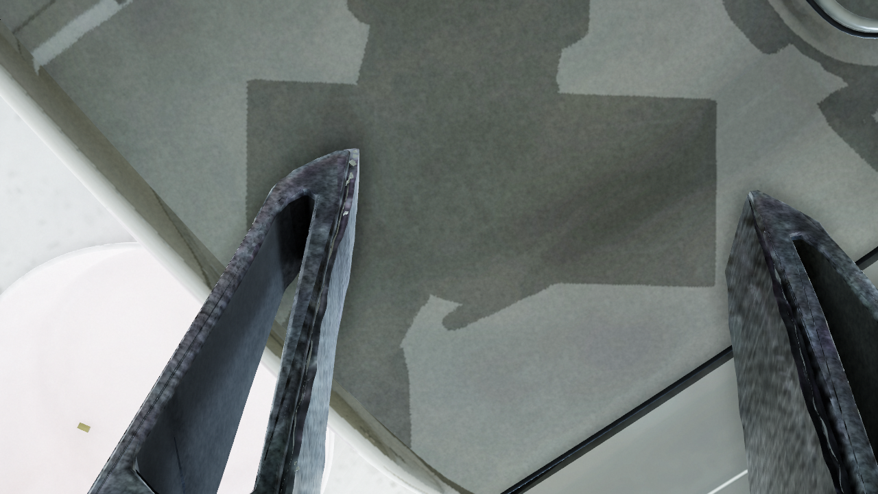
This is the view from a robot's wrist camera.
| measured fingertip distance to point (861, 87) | 1.9 inches. |
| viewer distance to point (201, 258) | 5.6 inches. |
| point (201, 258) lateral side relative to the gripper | Left. |
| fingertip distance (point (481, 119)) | 0.8 inches. |
